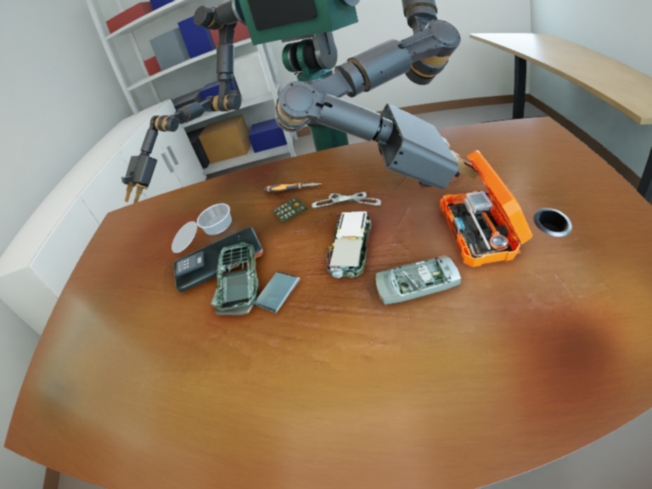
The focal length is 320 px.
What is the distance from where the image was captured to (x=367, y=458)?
27.5 cm

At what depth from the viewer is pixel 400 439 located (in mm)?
282

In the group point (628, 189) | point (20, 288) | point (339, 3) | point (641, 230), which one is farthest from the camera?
point (20, 288)

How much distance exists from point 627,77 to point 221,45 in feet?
6.23

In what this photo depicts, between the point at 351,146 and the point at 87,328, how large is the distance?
2.249 feet

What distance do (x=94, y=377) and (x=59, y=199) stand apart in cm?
117.9

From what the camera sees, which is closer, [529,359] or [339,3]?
[529,359]

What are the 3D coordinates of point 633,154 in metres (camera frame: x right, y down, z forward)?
(1.935, -0.563, 1.332)

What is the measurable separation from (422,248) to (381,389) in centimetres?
21.8

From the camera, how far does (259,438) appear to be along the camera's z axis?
0.31 meters

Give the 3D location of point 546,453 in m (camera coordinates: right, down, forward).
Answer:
(0.220, 0.209, 0.224)

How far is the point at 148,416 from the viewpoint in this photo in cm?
34.7

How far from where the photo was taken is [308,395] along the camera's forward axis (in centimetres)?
34.0

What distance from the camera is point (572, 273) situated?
361 mm

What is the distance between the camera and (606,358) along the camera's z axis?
266 millimetres

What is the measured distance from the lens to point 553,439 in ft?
0.76

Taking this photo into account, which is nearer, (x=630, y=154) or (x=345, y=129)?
(x=345, y=129)
